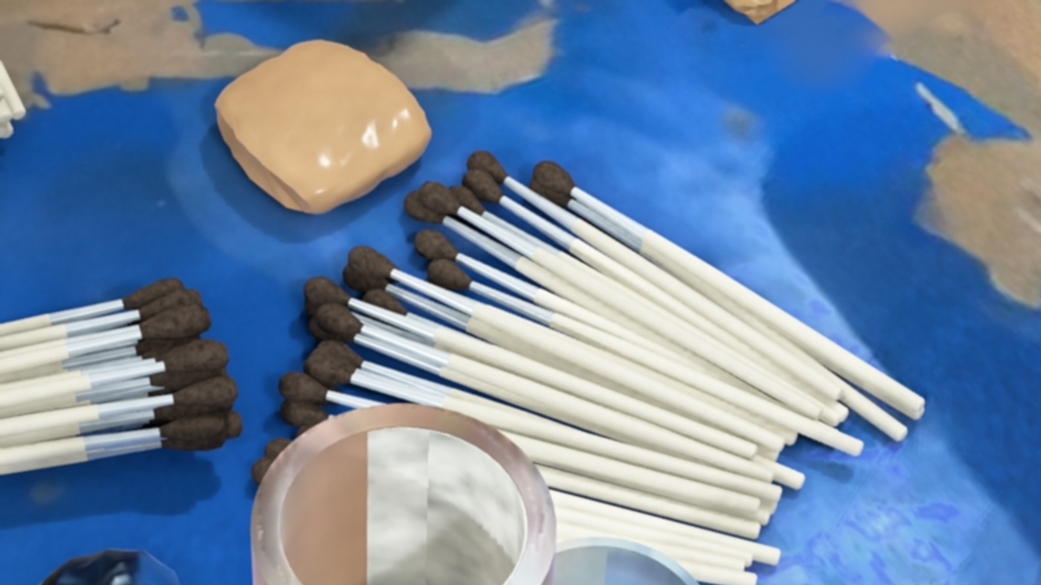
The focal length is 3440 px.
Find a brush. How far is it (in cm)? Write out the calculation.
Location: (312, 287)
Endpoints: (304, 285), (757, 446)
Apparent size = √((757 - 304)² + (446 - 285)²) = 481 px
True size ≈ 19.4 cm
Distance from the camera = focal length · true size / apparent size = 3440 · 19.4 / 481 = 138.7 cm
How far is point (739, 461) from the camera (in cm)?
134.6
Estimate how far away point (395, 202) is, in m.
1.438
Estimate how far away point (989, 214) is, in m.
1.448
